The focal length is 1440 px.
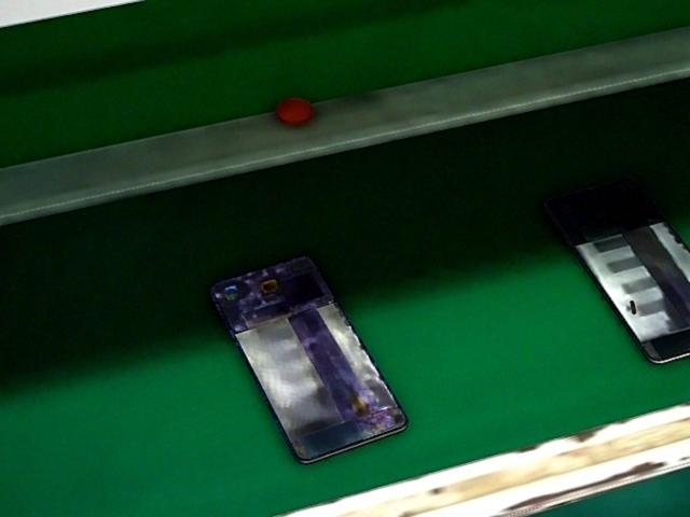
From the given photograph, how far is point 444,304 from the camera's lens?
95.8 centimetres

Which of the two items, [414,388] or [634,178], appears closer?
[414,388]

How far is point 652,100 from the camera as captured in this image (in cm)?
110.9

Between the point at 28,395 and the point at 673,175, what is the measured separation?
48.5 centimetres

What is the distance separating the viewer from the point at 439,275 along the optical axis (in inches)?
38.45

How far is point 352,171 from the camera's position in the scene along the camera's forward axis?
1.051 m

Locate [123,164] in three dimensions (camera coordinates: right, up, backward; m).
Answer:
(-0.161, 0.069, -1.043)

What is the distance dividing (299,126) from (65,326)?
0.245 meters

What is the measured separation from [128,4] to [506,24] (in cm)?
31.1

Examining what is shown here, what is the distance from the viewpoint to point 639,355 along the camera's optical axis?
3.037 ft

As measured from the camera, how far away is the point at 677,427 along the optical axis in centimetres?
87.4

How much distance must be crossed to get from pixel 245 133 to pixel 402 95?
12.7cm

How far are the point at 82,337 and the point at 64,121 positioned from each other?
0.217m

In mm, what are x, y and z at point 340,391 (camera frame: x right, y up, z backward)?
(-3, -83, -899)

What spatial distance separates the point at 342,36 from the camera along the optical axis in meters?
1.158

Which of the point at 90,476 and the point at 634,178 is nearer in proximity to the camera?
the point at 90,476

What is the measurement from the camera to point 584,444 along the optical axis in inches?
34.05

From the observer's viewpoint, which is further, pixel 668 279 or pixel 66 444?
pixel 668 279

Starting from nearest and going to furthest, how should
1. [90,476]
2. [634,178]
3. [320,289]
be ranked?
[90,476] → [320,289] → [634,178]

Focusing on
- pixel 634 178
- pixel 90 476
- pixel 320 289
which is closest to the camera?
pixel 90 476

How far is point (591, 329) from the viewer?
0.942m

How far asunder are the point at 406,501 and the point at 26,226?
0.353m

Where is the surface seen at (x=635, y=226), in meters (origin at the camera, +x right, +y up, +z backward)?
(0.203, 0.022, -1.002)
